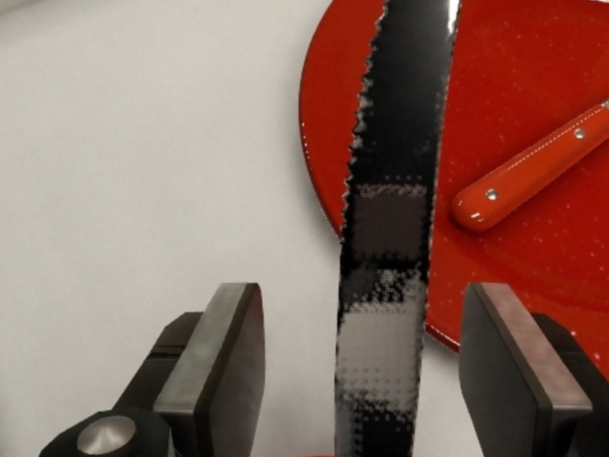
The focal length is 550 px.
How much distance lies between the knife at pixel (392, 296) and the surface at (569, 201), point to point in inches? About 6.2 in.
How much distance lies between the surface at (284, 308) and the surface at (202, 40), point to point in inches? About 5.8 in.
How much distance lies between the surface at (394, 286) and the surface at (35, 257), point to point in inches? About 7.2 in.
How much distance lies between the surface at (297, 70) and the surface at (181, 310), point to point in inches? About 5.0 in.
Can you tell if the surface at (181, 310) is closer to the camera than the knife at pixel (392, 296)? (yes/no) No.
Give me the depth of the surface at (202, 40). I need it in inches. About 11.1 in.
